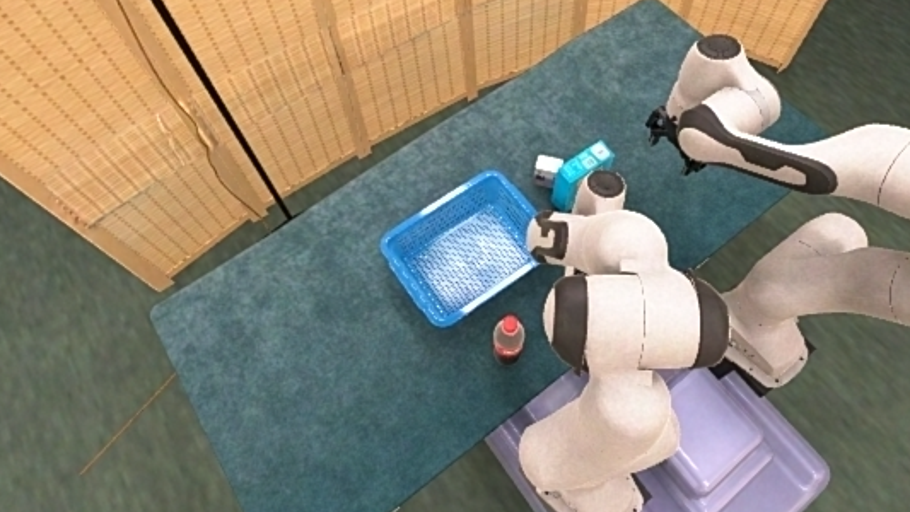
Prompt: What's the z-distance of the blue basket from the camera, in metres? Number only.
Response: 1.46

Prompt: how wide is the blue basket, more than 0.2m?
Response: yep

